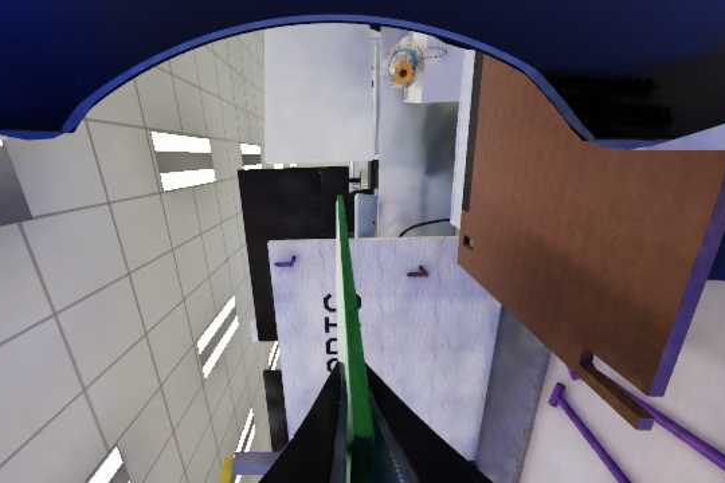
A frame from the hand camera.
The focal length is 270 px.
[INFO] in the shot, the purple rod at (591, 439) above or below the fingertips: below
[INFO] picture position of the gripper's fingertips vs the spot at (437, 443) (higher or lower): higher
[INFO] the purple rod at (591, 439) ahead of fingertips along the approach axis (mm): 123
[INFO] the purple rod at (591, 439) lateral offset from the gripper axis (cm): right 23.3
